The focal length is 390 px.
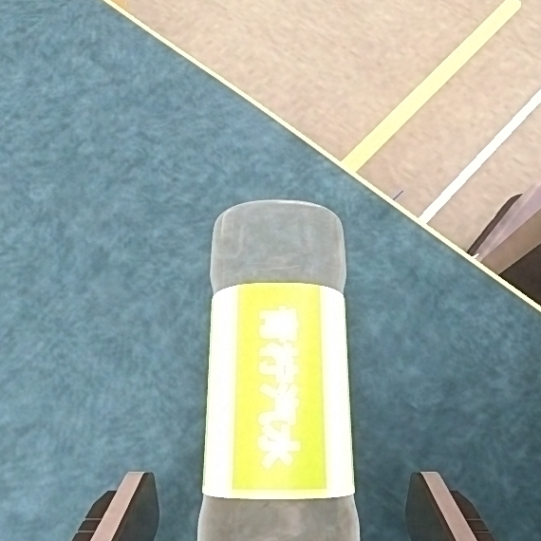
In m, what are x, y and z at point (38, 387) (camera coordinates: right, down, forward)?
(-0.106, 0.056, 0.174)

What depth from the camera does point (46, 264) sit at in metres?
0.200

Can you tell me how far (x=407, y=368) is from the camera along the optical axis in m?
0.176

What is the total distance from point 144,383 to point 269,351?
80 mm

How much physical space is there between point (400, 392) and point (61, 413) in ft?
0.507

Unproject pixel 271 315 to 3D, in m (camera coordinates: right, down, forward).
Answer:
(0.001, 0.018, 0.131)

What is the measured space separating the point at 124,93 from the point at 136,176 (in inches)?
2.11

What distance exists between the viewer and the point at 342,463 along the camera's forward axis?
0.376 ft

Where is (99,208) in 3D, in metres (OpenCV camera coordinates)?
(-0.088, -0.027, 0.213)

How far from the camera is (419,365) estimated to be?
0.578 feet

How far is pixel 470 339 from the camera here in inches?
7.14

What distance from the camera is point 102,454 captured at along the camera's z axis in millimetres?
161

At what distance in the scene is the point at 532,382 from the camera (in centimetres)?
17.2

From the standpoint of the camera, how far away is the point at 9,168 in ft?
0.735

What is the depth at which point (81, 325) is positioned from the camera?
18.6 cm

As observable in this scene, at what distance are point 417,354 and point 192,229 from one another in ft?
0.417
